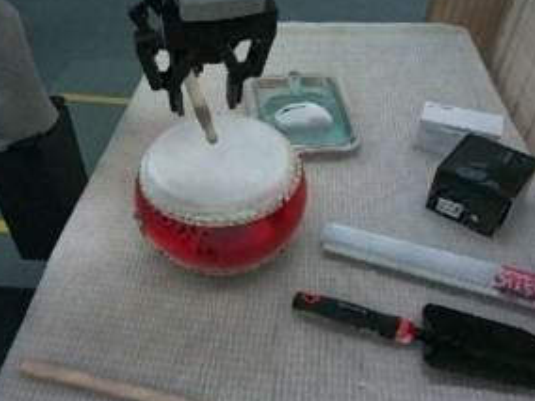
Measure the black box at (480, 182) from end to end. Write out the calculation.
Physical span: about 12.6 cm
Endpoints: (440, 164), (521, 202)
Span in the image = sqrt((521 - 440)^2 + (202 - 164)^2) = 89 px
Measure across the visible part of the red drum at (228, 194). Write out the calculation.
Physical span: about 22.7 cm
Endpoints: (134, 194), (307, 194)
Span in the image = 307 - 134 = 173 px
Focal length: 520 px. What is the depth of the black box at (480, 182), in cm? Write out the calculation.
Distance from the camera = focal length * physical span / span in the image = 520 * 12.6 / 89 = 73.6 cm
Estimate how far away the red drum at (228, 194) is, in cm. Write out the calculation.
Distance from the camera = focal length * physical span / span in the image = 520 * 22.7 / 173 = 68.2 cm
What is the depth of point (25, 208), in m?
1.057
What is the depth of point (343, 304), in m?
0.618
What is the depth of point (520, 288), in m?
0.617
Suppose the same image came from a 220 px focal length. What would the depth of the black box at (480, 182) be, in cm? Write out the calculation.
Distance from the camera = focal length * physical span / span in the image = 220 * 12.6 / 89 = 31.1 cm
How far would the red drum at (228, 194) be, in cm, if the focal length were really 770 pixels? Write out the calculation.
Distance from the camera = focal length * physical span / span in the image = 770 * 22.7 / 173 = 101.0 cm
